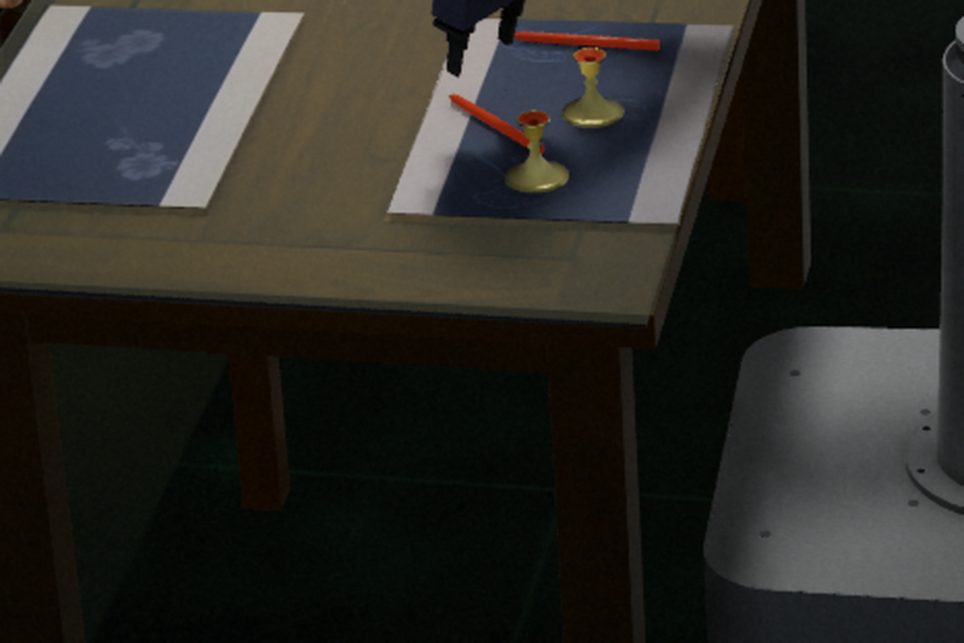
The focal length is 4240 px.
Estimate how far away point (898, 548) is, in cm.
452.3
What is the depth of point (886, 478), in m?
4.645
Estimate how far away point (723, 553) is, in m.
4.542
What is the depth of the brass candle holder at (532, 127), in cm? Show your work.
Actual span ~ 8.3 cm
Edges: (536, 112), (536, 191)
Span in the image = 191 - 112 = 79 px
Depth = focal length * actual span / span in the image = 4240 * 8.3 / 79 = 445.5 cm
